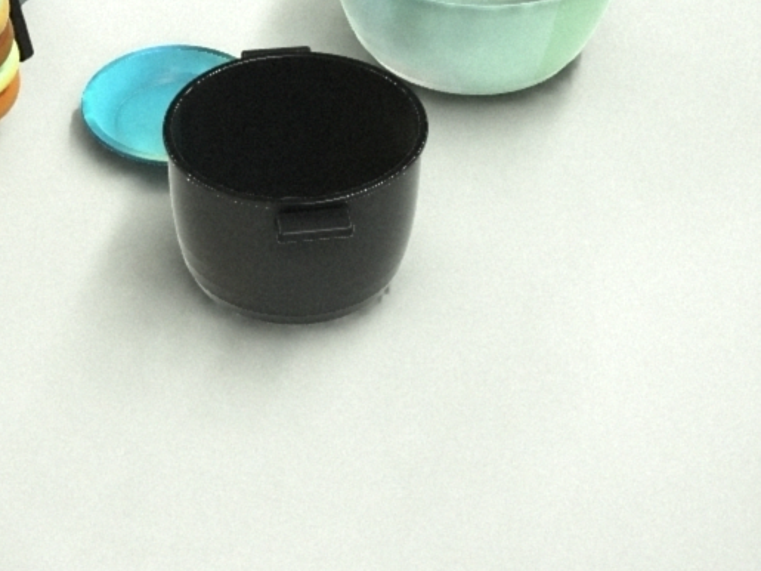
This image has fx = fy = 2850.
(1) Determine whether the black pot is narrower than 0.9ft.
Solution: Yes.
(2) Find the distance between the black pot and the camera.
Solution: Roughly 4.5ft.
